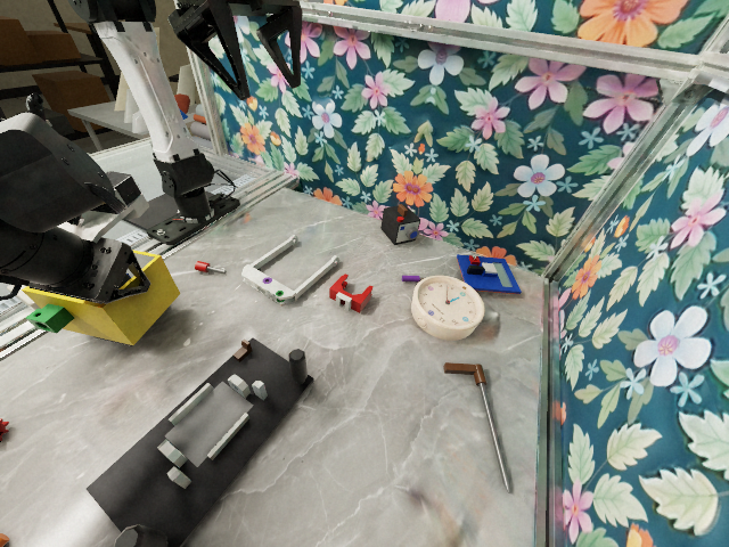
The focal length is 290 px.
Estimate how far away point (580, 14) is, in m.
0.442
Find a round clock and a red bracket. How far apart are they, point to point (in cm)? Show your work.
Round clock: at (432, 299), depth ≈ 52.1 cm
Red bracket: at (335, 290), depth ≈ 52.0 cm
Gap in the image plane ≈ 17.5 cm
Depth gap = 52.1 - 52.0 = 0.1 cm
Straight-line distance = sqrt(gap in the image plane^2 + depth gap^2) = sqrt(17.5^2 + 0.1^2) = 17.5 cm
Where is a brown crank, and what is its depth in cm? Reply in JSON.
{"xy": [481, 382], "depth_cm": 42.8}
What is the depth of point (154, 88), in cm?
46.9
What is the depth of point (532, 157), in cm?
58.0
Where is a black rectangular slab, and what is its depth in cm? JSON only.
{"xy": [164, 467], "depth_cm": 32.5}
